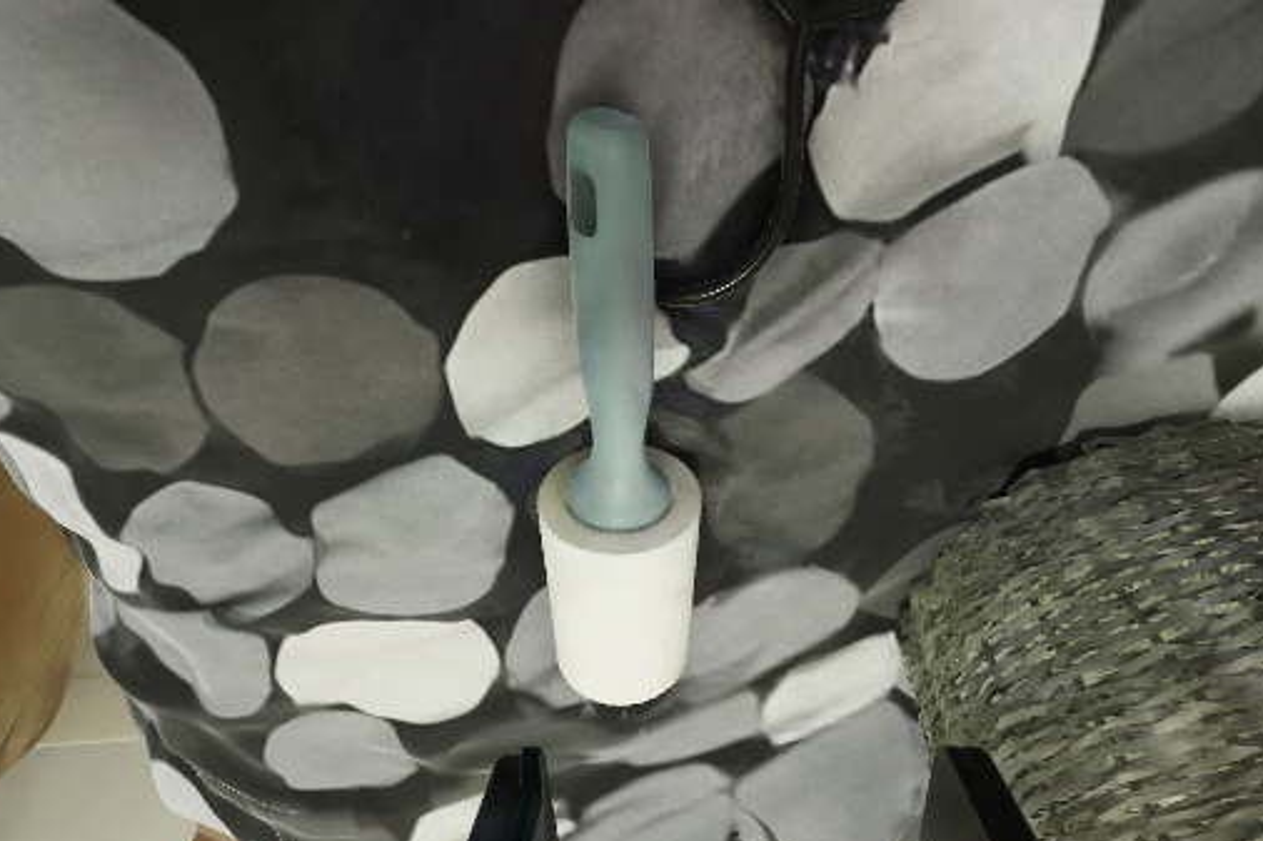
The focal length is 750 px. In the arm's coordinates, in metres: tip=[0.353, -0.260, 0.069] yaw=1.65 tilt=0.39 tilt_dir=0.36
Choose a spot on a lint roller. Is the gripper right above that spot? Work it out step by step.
Lint roller: at (652, 507)
Going straight down, the gripper lands at: (647, 279)
Error right in the image ≈ -0.001 m
Error up in the image ≈ -0.087 m
Image right, in the arm's axes = (cos(yaw), sin(yaw)) = (cos(1.65), sin(1.65)) = (-0.079, 0.997)
Image up, in the arm's axes = (-sin(yaw), cos(yaw)) = (-0.997, -0.079)
Move = error right × image right + error up × image up = -0.001 × (-0.079, 0.997) + (-0.087) × (-0.997, -0.079) = (0.087, 0.006) m
Target = tip + move = (0.353, -0.260) + (0.087, 0.006) = (0.440, -0.254) m
Length of the move = √(0.087² + 0.006²) = 0.087 m
Lined up (within 0.02 m)? 0.087 ≥ 0.02, so no
